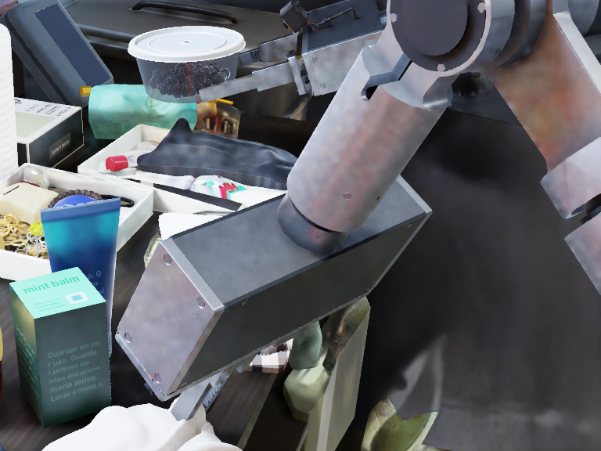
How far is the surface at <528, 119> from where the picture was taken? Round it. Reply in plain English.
The depth is 39 cm.

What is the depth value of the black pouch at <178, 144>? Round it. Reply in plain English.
92 cm from the camera.

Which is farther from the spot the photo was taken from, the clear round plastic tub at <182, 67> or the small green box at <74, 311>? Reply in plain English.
The clear round plastic tub is deeper.

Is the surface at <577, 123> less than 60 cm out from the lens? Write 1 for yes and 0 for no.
1

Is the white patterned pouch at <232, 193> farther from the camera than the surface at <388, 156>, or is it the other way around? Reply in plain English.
I think the white patterned pouch at <232, 193>.

